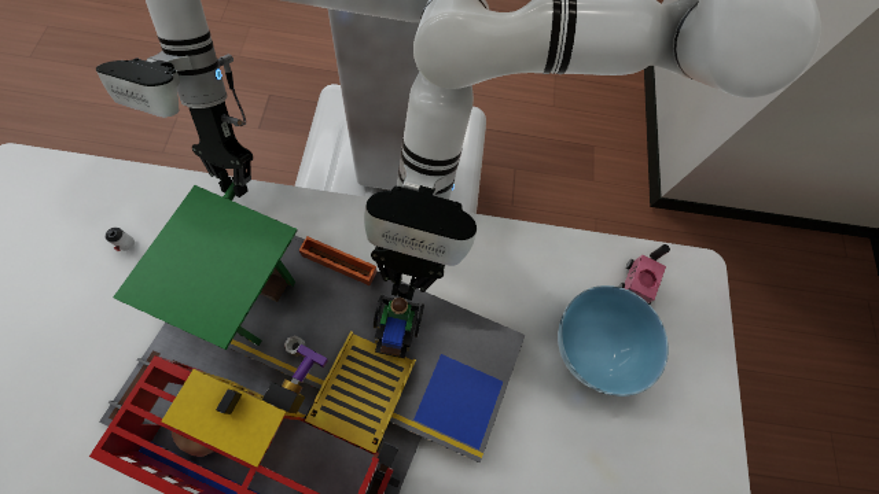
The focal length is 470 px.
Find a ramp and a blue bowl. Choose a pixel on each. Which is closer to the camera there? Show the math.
Ramp: pixel (368, 380), depth ~ 61.2 cm
Blue bowl: pixel (603, 323), depth ~ 71.3 cm
Compare the depths: 61.2 < 71.3
Closer: ramp
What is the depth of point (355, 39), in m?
0.738
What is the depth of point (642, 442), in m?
0.663
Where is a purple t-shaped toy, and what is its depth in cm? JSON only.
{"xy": [308, 360], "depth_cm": 54.0}
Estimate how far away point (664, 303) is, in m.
0.742
